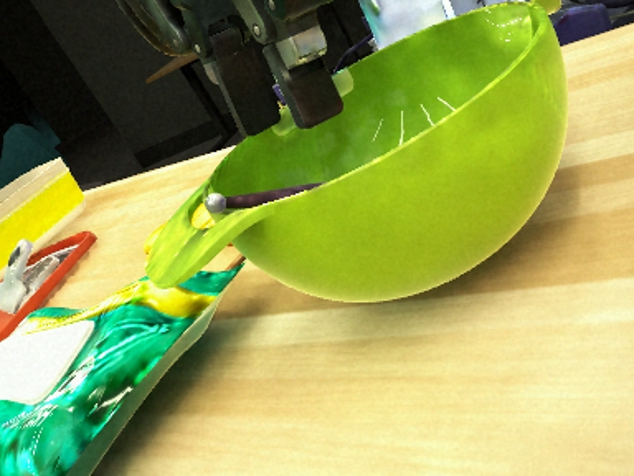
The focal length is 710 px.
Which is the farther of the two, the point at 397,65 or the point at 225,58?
the point at 397,65

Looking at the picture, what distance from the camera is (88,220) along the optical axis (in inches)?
35.14

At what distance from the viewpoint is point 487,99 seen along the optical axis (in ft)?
0.887

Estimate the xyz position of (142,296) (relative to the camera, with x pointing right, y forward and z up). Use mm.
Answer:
(-101, 415, -34)

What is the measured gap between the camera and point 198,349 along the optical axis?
0.431 meters

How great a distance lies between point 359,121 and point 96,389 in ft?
0.717

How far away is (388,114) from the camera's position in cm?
44.2

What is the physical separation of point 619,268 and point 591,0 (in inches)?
27.47

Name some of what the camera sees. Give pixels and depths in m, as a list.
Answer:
- green bowl (481, 106): 0.269 m

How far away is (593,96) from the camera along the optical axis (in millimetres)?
442

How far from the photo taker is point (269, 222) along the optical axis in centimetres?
29.4

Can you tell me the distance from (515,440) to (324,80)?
16.2 centimetres

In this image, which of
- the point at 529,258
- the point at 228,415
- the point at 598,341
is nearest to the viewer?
the point at 598,341

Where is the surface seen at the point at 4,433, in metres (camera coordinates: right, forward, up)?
(-0.157, 0.364, -0.098)

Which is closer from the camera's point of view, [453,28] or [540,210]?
[540,210]

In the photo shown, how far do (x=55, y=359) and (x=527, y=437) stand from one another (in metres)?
0.273

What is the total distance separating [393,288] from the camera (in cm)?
31.1

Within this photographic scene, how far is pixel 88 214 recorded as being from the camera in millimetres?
926
